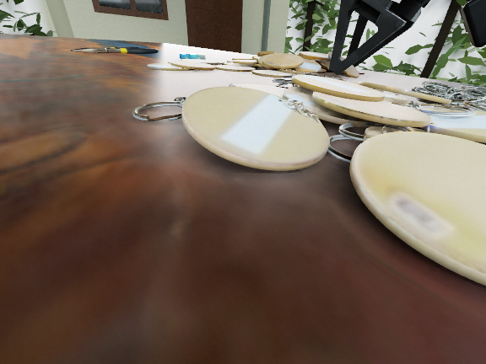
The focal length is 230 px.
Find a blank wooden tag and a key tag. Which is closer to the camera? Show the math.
Blank wooden tag: at (191, 66), depth ≈ 24.1 cm
Key tag: at (278, 141), depth ≈ 7.0 cm
Compare the depths: 7.0 < 24.1
Closer: key tag
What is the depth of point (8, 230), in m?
0.040
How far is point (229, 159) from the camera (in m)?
0.060
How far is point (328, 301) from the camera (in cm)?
3.3
